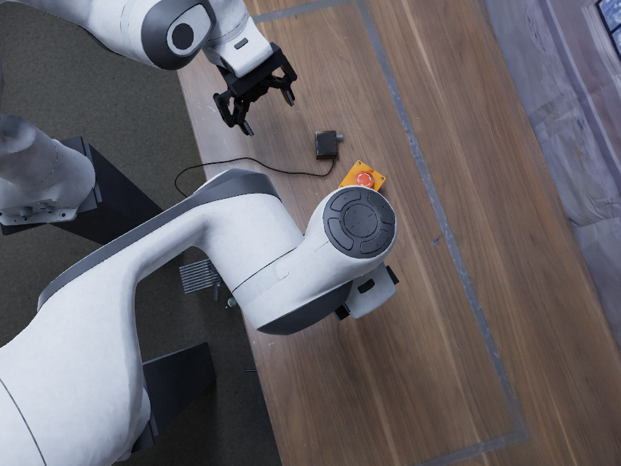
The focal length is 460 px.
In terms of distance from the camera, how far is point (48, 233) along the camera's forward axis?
5.918ft

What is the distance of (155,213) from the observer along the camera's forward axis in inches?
59.01

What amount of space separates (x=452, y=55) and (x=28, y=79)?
1.765 meters

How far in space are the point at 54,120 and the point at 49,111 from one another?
0.048 m

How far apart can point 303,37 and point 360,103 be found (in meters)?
0.208

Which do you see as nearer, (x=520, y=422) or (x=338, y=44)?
(x=520, y=422)

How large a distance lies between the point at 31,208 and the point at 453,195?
892 mm

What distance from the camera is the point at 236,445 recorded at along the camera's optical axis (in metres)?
1.714

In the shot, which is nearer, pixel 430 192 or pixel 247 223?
pixel 247 223

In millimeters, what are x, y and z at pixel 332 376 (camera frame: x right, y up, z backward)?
(44, -293, -943)

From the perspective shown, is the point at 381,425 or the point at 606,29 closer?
the point at 606,29

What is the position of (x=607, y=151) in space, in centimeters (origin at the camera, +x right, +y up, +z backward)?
(53.7, 14.8, -86.0)

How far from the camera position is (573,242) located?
3.372 ft

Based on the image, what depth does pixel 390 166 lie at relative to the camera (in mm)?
1031

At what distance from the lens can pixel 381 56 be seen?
1.078 meters

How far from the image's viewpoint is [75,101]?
1.909m

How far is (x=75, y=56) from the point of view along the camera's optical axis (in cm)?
194.5

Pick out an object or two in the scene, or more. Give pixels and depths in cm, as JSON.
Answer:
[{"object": "black block", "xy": [327, 143], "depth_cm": 100.0}]
